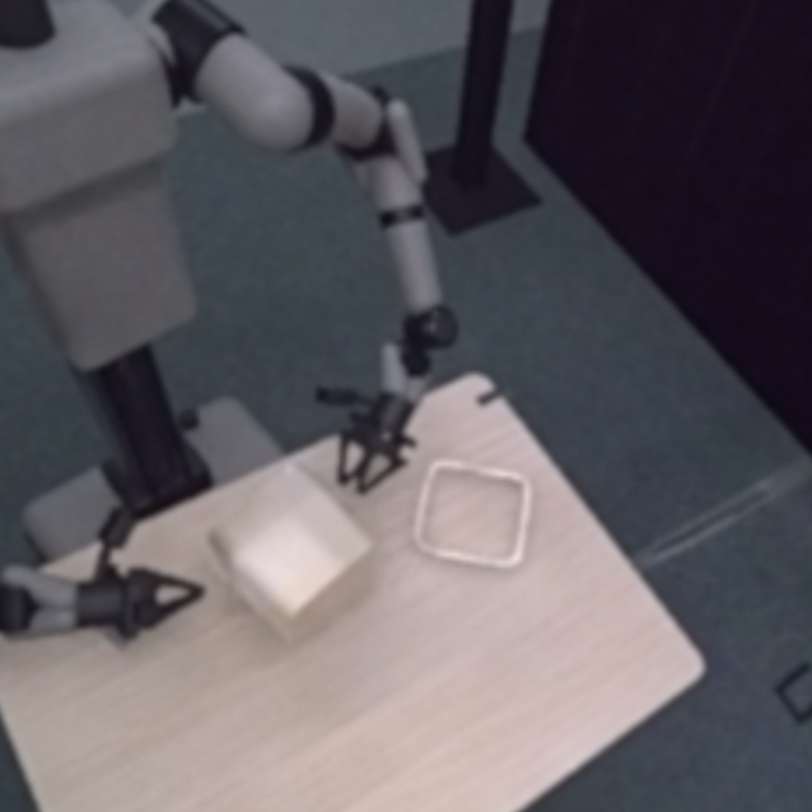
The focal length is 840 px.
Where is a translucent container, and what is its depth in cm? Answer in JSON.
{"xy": [253, 519], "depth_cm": 102.6}
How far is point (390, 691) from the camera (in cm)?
110.1
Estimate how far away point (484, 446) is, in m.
1.326
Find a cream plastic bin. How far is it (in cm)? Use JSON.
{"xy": [281, 575], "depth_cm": 100.6}
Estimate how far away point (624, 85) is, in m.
2.218
